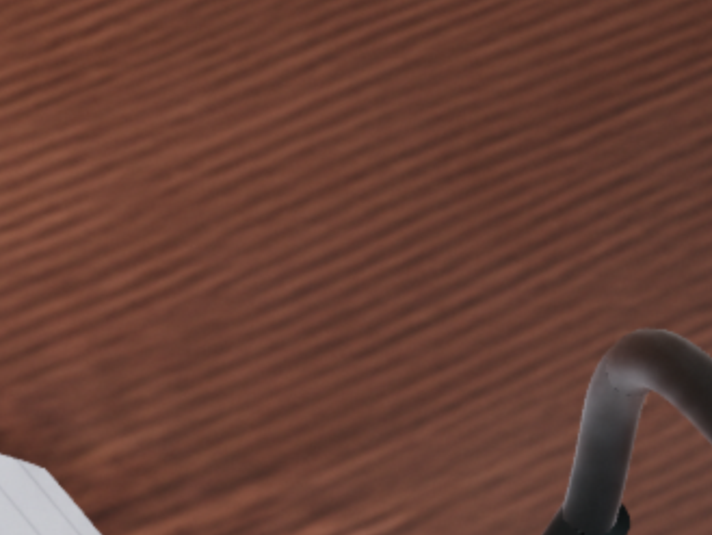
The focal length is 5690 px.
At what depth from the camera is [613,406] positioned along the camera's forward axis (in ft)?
1.154

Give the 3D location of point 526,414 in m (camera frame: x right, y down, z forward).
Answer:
(0.016, 0.014, 0.523)

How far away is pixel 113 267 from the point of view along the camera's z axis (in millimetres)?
519

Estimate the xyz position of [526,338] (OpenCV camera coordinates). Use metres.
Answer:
(0.016, 0.007, 0.529)

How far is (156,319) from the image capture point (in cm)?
51.6

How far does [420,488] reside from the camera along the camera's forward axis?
512 mm

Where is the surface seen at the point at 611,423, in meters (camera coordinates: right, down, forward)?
(0.016, 0.010, 0.356)

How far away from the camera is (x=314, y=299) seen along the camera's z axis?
1.720 feet

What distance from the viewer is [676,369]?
12.74 inches

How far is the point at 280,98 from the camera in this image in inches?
21.30

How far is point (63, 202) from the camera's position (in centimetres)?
52.3

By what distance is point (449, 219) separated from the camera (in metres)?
0.537
